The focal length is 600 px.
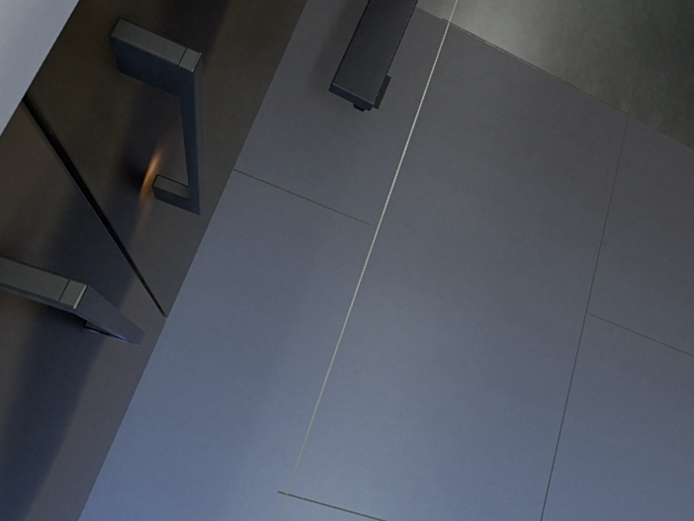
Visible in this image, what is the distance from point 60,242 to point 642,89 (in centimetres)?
130.0

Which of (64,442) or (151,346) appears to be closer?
(64,442)

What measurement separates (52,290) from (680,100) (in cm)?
141.3

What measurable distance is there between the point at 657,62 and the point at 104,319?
1.379 metres

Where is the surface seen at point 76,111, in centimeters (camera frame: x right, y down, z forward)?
(-10.1, -5.7, 24.5)

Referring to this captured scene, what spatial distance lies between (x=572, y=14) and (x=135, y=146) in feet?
3.909

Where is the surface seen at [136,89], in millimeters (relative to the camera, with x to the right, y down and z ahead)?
(-99, -83, 308)

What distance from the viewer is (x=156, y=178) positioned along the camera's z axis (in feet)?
1.401

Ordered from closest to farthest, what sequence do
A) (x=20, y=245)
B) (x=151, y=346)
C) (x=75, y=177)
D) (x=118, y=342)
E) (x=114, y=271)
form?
1. (x=20, y=245)
2. (x=75, y=177)
3. (x=114, y=271)
4. (x=118, y=342)
5. (x=151, y=346)

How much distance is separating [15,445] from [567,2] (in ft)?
4.271

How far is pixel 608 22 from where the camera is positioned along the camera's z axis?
1.272m

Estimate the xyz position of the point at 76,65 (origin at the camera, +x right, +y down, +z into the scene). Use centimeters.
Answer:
(-9.4, -7.0, 22.8)

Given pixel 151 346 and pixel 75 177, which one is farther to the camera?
pixel 151 346

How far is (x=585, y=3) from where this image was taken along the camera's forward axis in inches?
49.89

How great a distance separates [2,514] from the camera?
15.64 inches

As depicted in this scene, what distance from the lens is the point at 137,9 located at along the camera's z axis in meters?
0.264

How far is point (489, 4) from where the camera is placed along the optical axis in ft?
3.968

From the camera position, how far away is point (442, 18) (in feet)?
3.864

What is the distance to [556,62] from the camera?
1219 mm

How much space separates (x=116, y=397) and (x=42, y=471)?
0.227 m

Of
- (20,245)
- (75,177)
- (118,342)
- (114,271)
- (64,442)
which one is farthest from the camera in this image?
(118,342)

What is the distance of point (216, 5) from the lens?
0.396 metres

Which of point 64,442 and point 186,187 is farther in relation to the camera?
point 64,442
